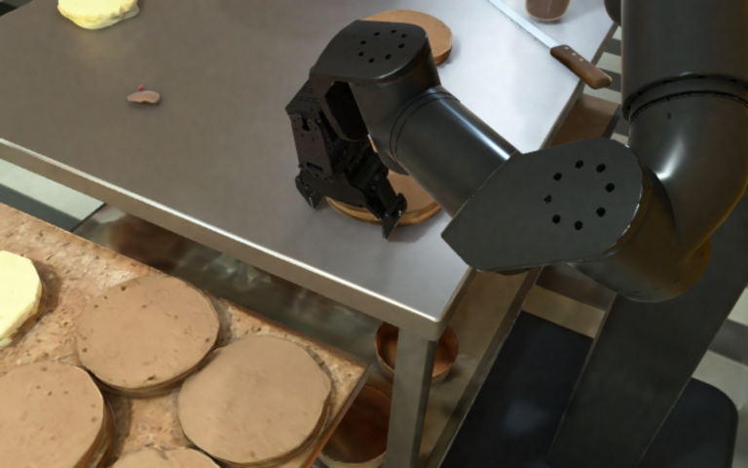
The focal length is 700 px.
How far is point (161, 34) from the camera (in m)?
1.19
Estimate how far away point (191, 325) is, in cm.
82.2
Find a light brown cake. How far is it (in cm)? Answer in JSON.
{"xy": [272, 424], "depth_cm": 74.4}
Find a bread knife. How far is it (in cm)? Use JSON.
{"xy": [579, 65], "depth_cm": 113.8}
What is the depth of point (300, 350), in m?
0.81
